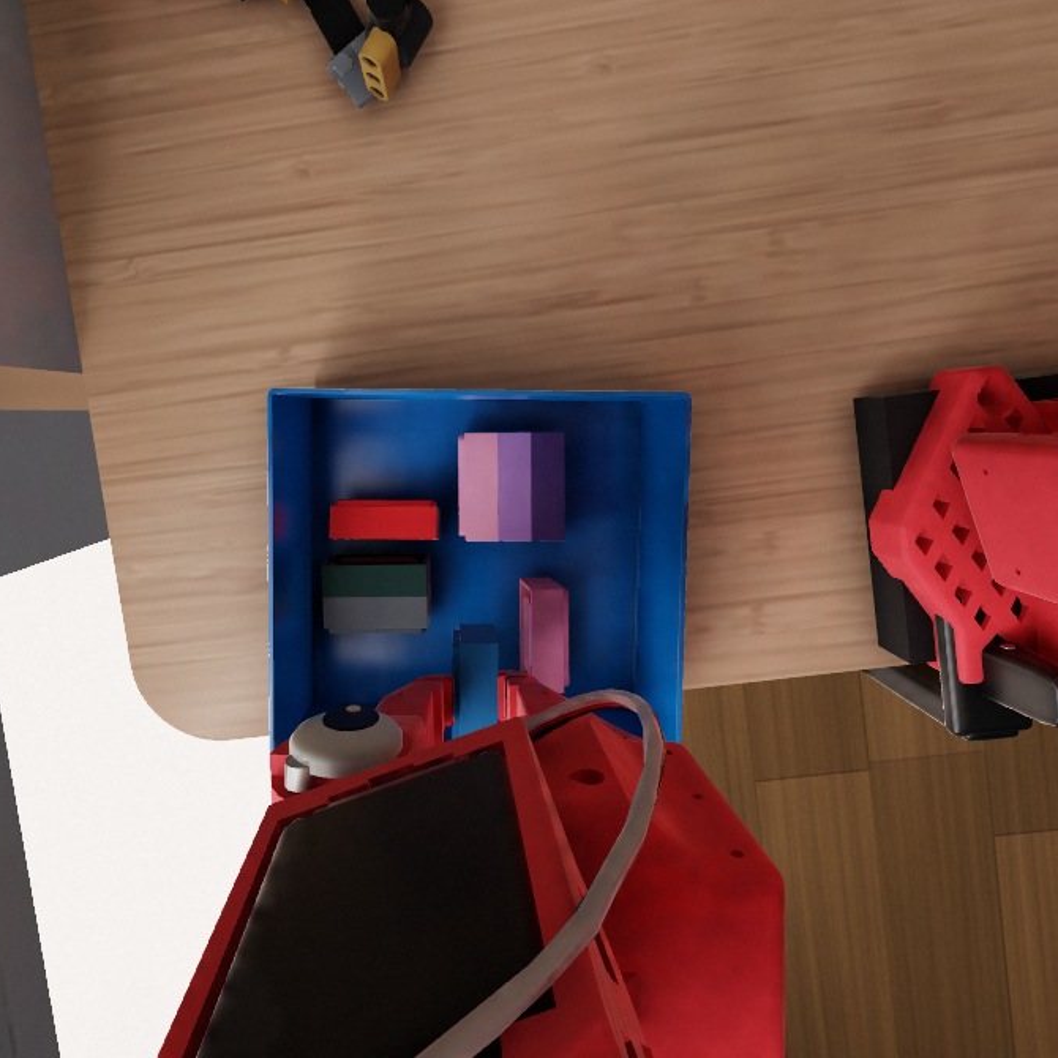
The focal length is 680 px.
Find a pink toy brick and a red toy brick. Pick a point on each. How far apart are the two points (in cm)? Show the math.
Pink toy brick: at (539, 626), depth ≈ 19.8 cm
Red toy brick: at (381, 512), depth ≈ 19.9 cm
Offset across the image ≈ 5.7 cm
Depth offset = 19.9 - 19.8 = 0.1 cm
Straight-line distance = √(offset across the image² + depth offset²) = √(5.7² + 0.1²) = 5.7 cm
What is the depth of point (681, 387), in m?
0.210
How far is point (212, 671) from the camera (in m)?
0.223
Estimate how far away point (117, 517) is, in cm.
22.1
